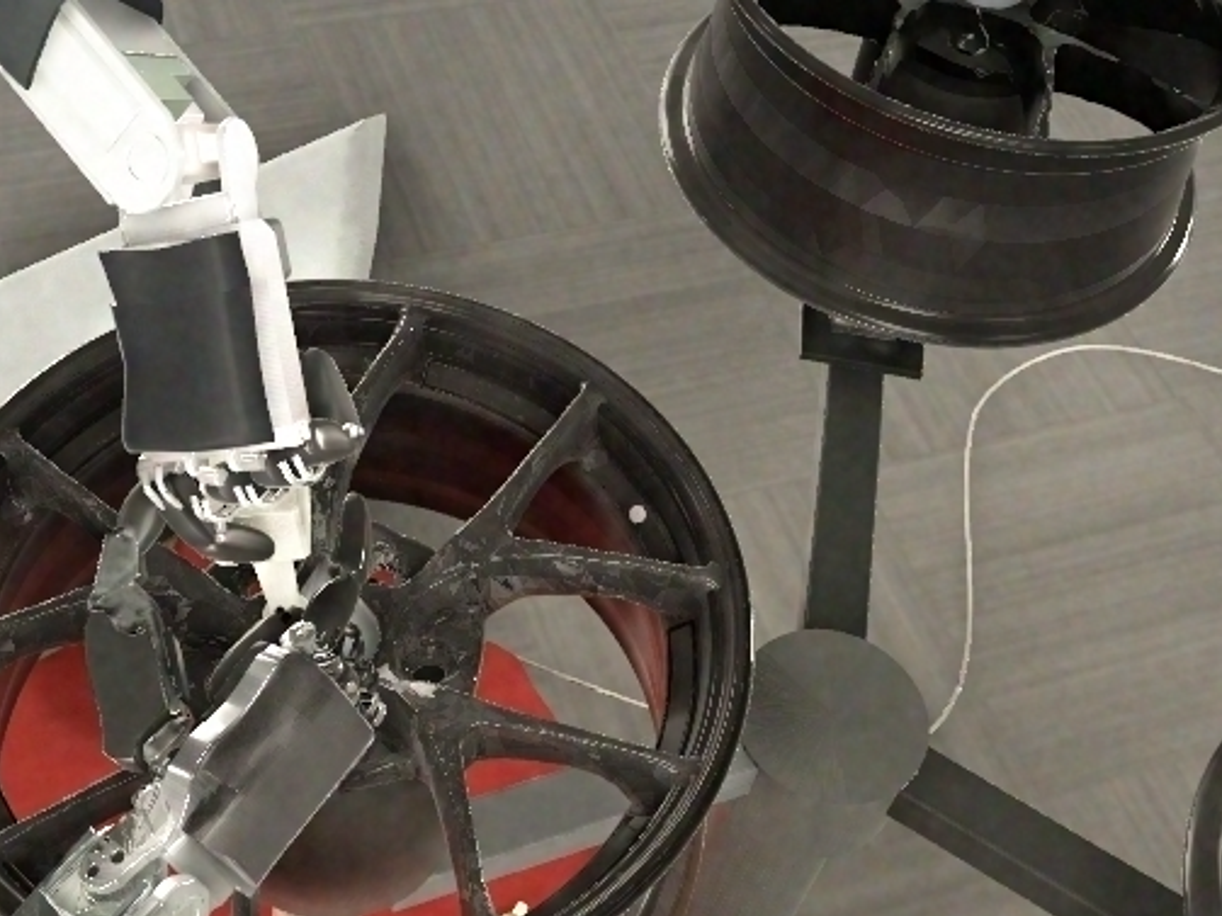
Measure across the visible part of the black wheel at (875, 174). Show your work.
Actual span ≈ 39.2 cm
Opposite edges: (673, 174), (1194, 174)
Apparent span = 1194 − 673 = 521 px
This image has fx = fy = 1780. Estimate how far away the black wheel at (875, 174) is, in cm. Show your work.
Distance from the camera = focal length × actual span / apparent span = 1780 × 39.2 / 521 = 133.9 cm
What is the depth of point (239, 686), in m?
0.720
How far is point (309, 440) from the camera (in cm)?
68.0
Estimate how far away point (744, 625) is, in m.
0.934
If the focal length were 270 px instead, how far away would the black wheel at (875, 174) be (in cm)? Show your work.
Distance from the camera = focal length × actual span / apparent span = 270 × 39.2 / 521 = 20.3 cm
